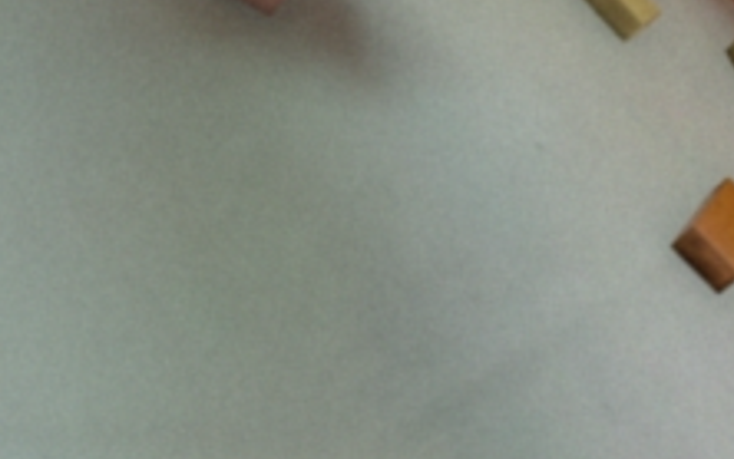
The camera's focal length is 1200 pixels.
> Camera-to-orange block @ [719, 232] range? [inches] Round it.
18
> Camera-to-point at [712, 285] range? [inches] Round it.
18
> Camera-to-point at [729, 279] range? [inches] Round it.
18
